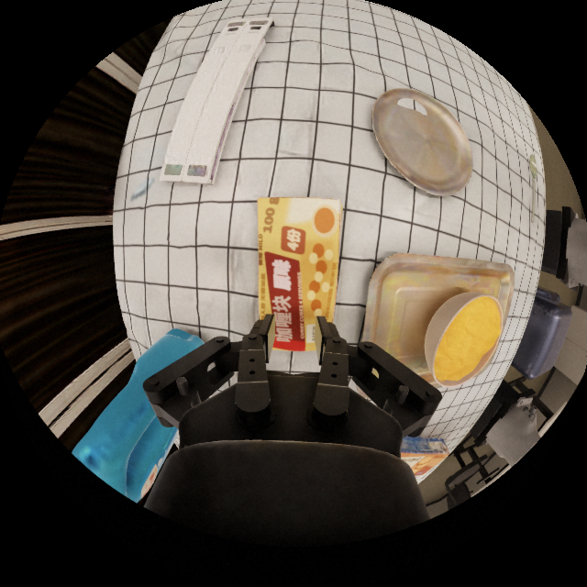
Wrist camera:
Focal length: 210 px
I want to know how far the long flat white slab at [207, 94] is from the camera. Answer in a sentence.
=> It's about 133mm away.
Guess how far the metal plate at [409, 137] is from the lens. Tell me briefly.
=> 155mm, roughly.
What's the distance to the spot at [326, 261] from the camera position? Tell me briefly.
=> 178mm from the camera.
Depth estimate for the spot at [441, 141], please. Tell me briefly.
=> 151mm.
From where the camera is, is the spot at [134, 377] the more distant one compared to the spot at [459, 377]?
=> No
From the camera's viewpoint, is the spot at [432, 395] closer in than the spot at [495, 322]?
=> Yes
